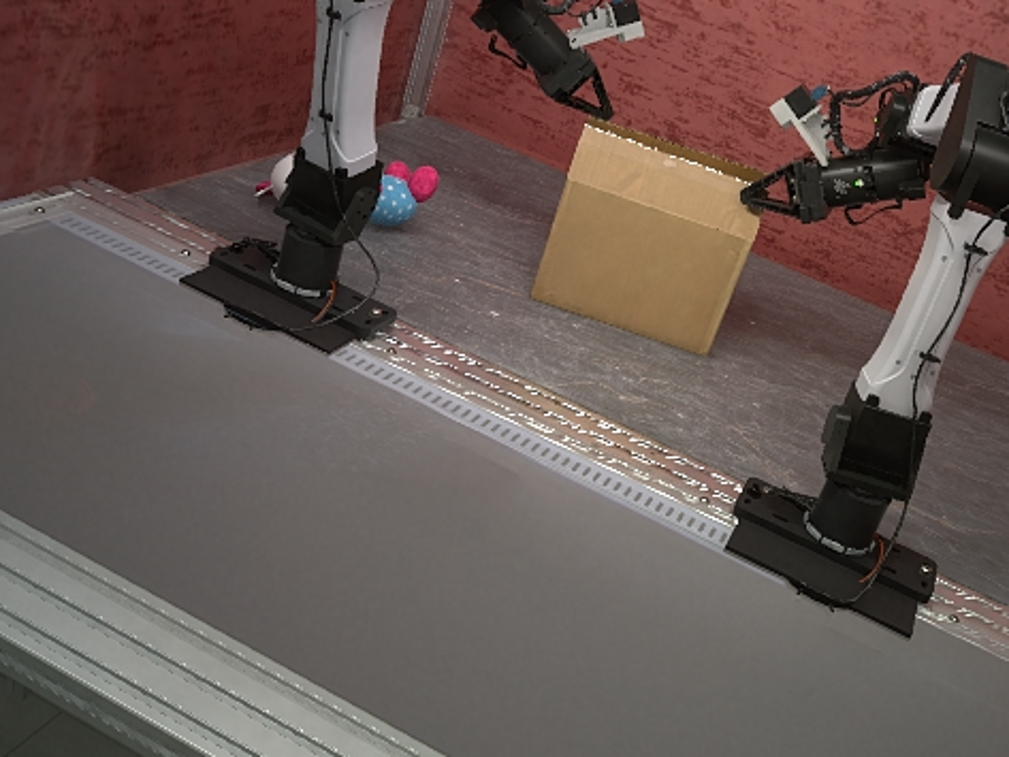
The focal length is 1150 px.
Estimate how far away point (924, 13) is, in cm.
165.4
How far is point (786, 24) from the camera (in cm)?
172.6
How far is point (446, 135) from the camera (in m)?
1.873
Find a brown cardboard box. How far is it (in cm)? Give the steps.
Position in the image: (626, 188)
Opposite edges: (559, 204), (744, 266)
Size in pixels = √((744 - 559)² + (266 - 204)²) = 195 px
True size ≈ 23.1 cm
Distance from the camera = focal length × true size / size in pixels = 1150 × 23.1 / 195 = 136.2 cm
